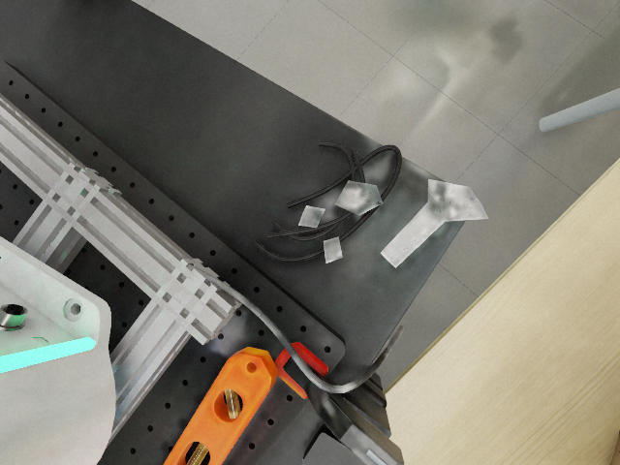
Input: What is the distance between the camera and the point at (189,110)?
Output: approximately 29.4 cm
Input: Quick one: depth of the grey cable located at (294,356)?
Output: approximately 22.6 cm
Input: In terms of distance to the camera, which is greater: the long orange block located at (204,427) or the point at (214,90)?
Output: the point at (214,90)
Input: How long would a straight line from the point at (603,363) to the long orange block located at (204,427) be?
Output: approximately 42.0 cm
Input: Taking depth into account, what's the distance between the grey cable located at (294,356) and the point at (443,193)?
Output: approximately 17.6 cm
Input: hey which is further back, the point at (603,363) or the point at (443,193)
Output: the point at (603,363)
